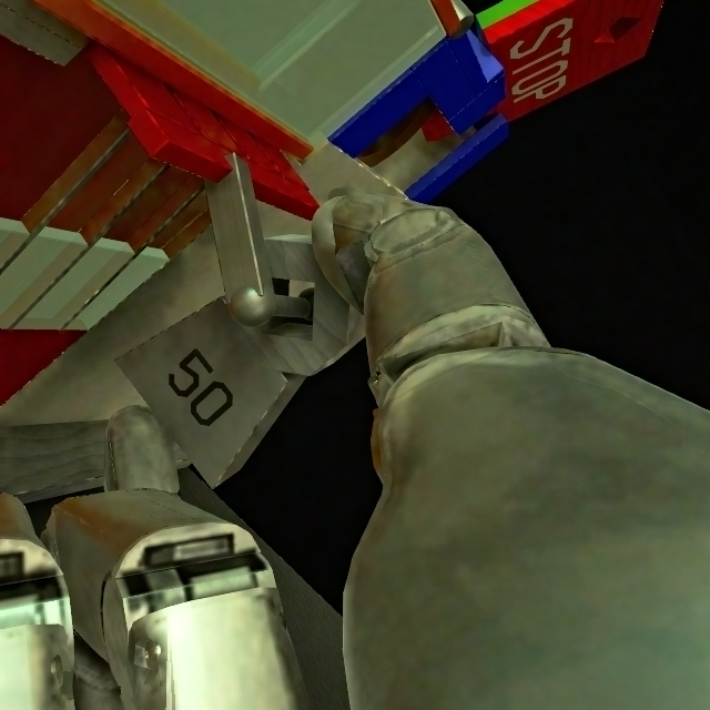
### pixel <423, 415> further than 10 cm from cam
No

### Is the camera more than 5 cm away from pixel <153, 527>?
Yes

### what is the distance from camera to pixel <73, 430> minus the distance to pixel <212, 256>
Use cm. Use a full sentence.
Along the depth axis, pixel <73, 430> lies beyond pixel <212, 256> by 3.5 cm.

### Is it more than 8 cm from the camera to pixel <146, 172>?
Yes

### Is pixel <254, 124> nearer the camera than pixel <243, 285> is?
No

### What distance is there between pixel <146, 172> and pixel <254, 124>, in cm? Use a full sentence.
Measured in 3D, the distance from pixel <146, 172> to pixel <254, 124> is 2.4 cm.

